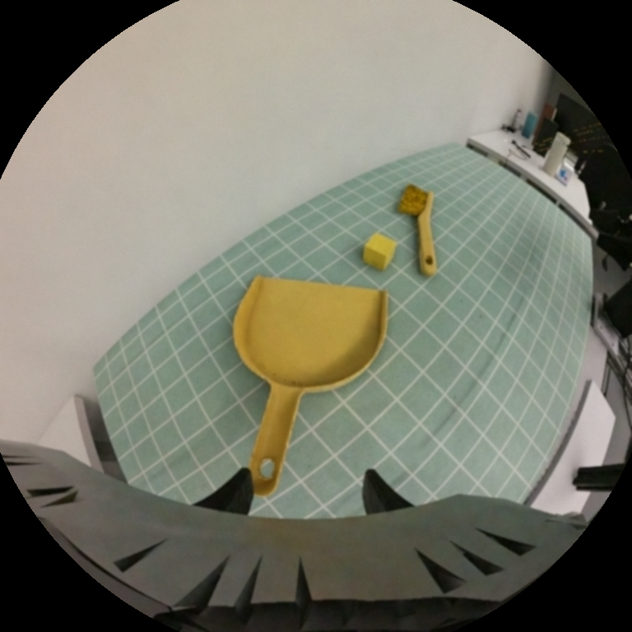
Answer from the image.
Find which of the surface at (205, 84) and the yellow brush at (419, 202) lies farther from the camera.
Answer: The yellow brush at (419, 202) is the more distant one.
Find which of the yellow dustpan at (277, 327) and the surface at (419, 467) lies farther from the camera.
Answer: The yellow dustpan at (277, 327) is the more distant one.
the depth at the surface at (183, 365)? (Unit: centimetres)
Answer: 28.7cm.
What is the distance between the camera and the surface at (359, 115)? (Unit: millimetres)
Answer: Looks like 331mm.
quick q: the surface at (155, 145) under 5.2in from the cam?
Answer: no
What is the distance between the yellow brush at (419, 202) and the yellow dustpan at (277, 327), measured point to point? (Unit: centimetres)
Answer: Around 34.8cm, point to point.
